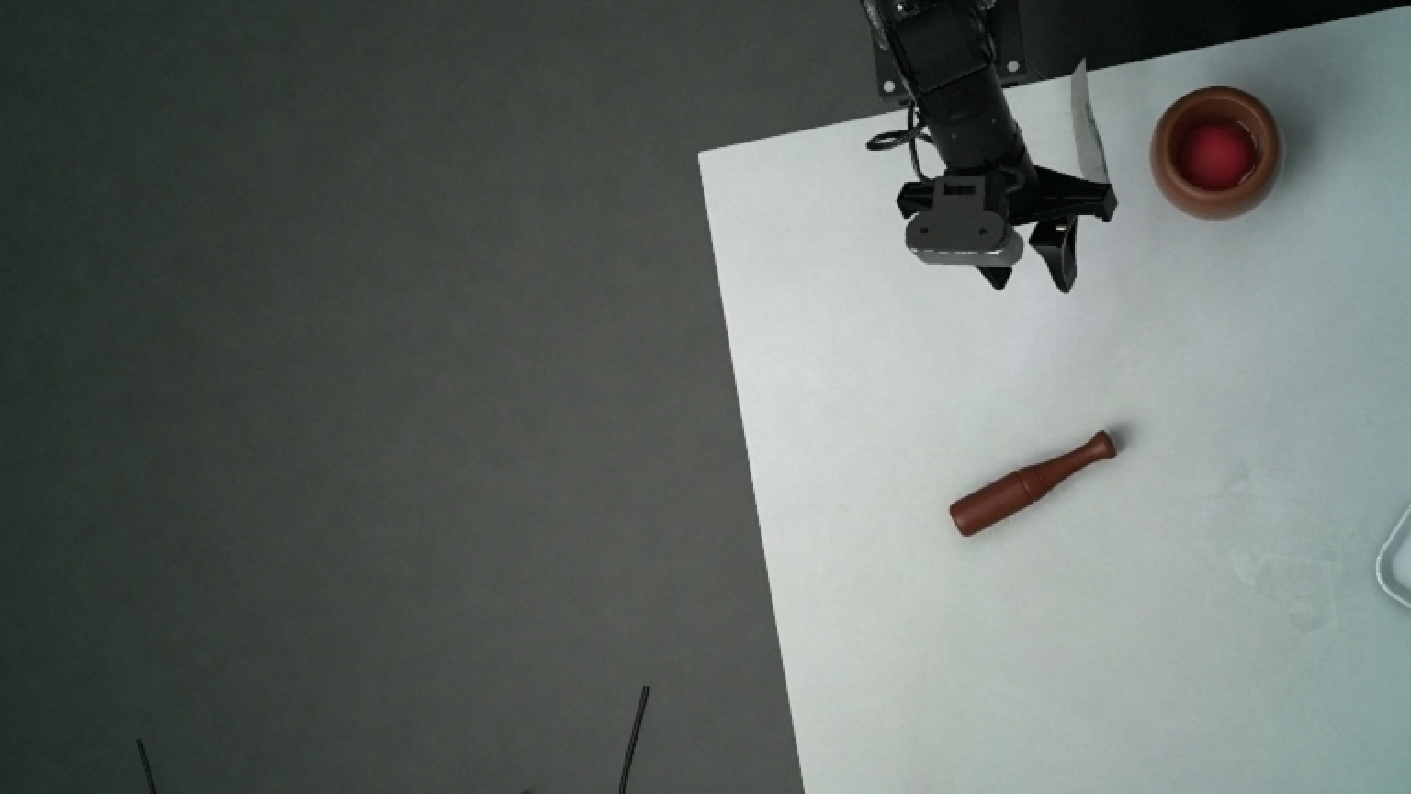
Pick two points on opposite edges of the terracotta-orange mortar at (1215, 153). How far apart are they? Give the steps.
Actual size ~ 10.3 cm
Edges: (1148, 153), (1285, 153)
Apparent size = 1285 - 1148 = 137 px
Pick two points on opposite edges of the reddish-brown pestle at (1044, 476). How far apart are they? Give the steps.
Actual size ~ 14.5 cm
Edges: (953, 523), (1114, 442)
Apparent size = sqrt((1114 - 953)**2 + (523 - 442)**2) = 180 px
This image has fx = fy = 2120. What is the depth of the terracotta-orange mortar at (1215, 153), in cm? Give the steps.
Depth = focal length * actual size / apparent size = 2120 * 10.3 / 137 = 159.4 cm
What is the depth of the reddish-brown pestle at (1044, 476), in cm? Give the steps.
Depth = focal length * actual size / apparent size = 2120 * 14.5 / 180 = 170.8 cm
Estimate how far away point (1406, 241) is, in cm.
169.2
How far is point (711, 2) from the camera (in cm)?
261.4
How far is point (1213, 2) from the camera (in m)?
2.284
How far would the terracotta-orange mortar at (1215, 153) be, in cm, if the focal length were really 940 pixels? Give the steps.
Depth = focal length * actual size / apparent size = 940 * 10.3 / 137 = 70.7 cm
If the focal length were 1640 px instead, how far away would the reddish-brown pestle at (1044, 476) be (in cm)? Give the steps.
Depth = focal length * actual size / apparent size = 1640 * 14.5 / 180 = 132.1 cm
